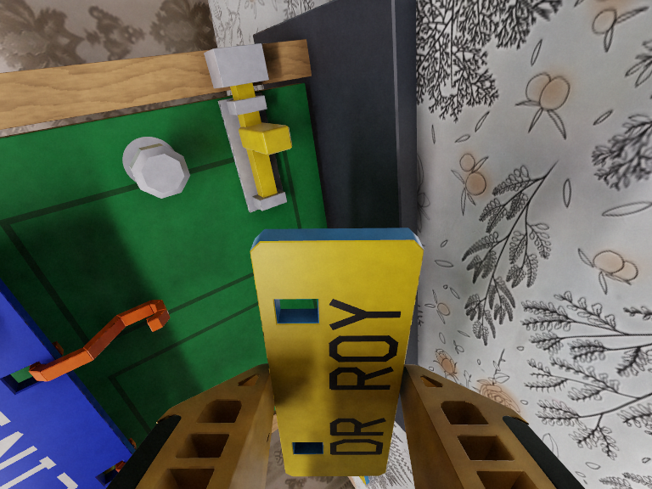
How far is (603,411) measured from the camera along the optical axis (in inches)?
5.71

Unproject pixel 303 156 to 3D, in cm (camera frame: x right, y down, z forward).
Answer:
(-1.5, -6.0, 21.8)

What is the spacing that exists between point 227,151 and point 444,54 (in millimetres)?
124

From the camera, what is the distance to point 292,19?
0.647ft

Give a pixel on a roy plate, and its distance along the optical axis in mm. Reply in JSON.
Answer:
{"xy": [318, 410], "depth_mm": 119}

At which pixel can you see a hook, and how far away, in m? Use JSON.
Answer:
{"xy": [145, 311], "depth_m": 0.159}

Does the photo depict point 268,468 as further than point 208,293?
Yes

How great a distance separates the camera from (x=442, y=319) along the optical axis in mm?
213

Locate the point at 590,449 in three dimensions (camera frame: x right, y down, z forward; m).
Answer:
(0.131, 0.101, 0.158)

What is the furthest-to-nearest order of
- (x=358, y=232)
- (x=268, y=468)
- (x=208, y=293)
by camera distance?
1. (x=268, y=468)
2. (x=208, y=293)
3. (x=358, y=232)

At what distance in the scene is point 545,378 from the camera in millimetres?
164

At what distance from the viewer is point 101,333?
0.476 ft

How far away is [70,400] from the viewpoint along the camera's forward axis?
14.5cm

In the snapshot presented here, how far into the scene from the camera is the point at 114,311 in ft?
0.600

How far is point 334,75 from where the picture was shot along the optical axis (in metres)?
0.185

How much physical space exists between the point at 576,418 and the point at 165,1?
1.556ft

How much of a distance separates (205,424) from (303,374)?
0.034m

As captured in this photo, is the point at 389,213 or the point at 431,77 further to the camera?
the point at 389,213

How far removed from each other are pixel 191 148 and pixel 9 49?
264mm
